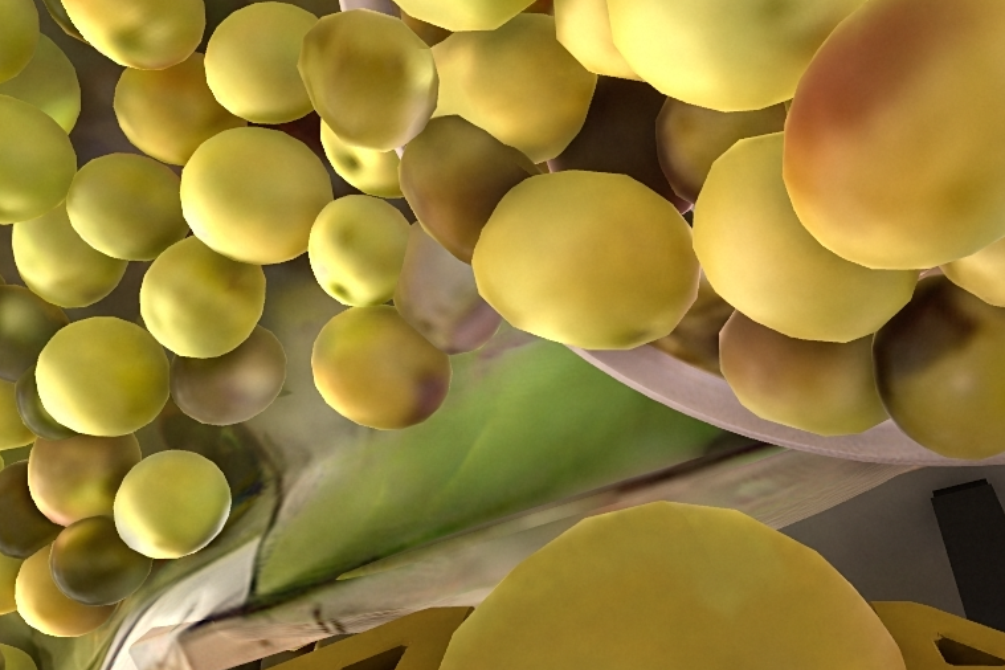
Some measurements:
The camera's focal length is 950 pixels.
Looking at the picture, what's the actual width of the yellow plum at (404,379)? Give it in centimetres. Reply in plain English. The width of the yellow plum at (404,379) is 4.3 centimetres.
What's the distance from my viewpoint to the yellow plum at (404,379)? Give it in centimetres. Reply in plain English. From the lens, the yellow plum at (404,379) is about 28.7 centimetres away.
